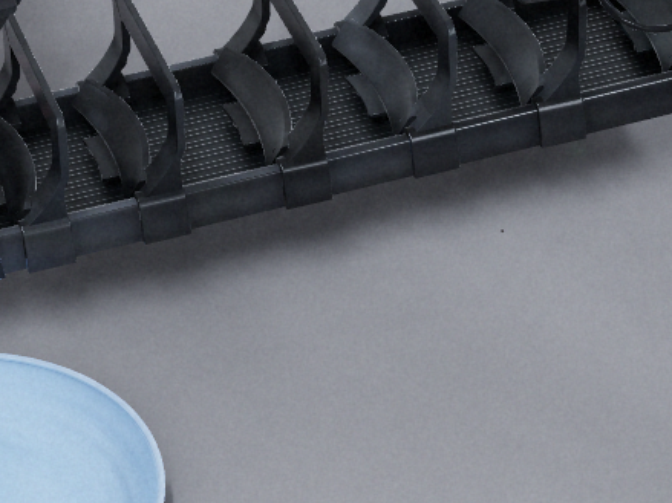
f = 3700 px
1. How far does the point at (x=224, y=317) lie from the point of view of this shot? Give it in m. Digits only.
1.78
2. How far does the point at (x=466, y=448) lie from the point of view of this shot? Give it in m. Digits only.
1.70
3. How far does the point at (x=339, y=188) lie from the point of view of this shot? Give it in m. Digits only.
1.76
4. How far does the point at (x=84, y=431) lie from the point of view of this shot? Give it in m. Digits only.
1.71
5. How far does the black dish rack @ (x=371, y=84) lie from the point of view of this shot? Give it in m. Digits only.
1.81
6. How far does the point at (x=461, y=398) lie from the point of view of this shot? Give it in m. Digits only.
1.73
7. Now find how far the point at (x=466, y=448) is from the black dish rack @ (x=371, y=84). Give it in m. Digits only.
0.21
